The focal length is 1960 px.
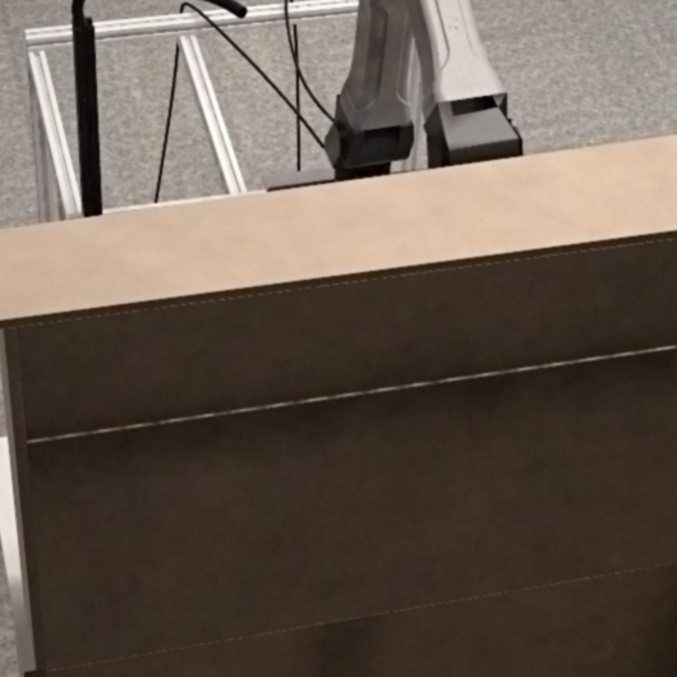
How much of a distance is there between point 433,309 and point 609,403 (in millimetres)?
217

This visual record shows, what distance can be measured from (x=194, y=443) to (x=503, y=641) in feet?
1.515

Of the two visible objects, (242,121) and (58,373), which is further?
(242,121)

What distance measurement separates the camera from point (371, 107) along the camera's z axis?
2.011 metres

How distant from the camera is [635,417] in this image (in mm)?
1679

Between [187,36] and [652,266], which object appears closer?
[652,266]

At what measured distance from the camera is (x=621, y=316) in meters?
1.587

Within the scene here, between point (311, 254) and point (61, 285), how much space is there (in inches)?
7.42

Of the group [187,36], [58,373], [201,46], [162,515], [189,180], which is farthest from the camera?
[201,46]

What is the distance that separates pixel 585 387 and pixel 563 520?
17.4 centimetres

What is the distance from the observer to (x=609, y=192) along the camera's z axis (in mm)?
1559

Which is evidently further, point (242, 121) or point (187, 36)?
point (242, 121)

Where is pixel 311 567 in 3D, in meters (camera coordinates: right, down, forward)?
(-0.024, 0.201, 1.715)

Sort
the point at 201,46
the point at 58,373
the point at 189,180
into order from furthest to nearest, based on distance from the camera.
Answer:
the point at 201,46 → the point at 189,180 → the point at 58,373

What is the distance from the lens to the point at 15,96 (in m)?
3.375

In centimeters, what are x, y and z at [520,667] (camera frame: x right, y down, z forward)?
(17.8, 32.1, 191.2)

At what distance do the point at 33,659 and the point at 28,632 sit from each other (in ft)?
0.098

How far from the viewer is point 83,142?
205.7cm

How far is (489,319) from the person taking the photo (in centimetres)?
155.1

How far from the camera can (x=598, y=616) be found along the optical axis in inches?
74.12

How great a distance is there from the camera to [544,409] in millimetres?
1641

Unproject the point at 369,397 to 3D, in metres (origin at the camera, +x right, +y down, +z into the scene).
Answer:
(0.025, 0.048, 1.576)

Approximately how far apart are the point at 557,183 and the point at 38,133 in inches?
41.95
